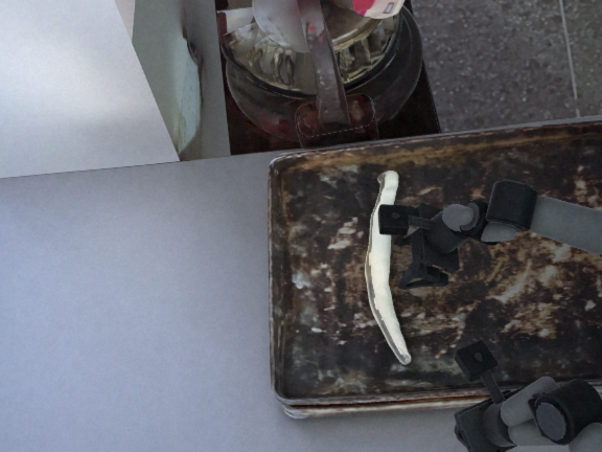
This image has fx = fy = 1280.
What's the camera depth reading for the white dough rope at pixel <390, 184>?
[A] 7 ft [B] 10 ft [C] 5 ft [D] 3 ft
[A]
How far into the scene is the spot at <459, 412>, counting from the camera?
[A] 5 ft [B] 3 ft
[A]
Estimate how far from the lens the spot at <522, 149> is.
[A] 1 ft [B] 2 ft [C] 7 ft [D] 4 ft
[C]
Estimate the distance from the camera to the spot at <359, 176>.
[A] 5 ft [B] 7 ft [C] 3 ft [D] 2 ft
[B]
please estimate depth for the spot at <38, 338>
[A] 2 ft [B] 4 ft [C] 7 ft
[C]
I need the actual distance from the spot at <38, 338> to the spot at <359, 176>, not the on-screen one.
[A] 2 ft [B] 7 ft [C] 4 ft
[A]
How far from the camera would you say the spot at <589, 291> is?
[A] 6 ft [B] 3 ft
[A]
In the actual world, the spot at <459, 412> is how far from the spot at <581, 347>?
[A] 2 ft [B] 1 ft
[B]
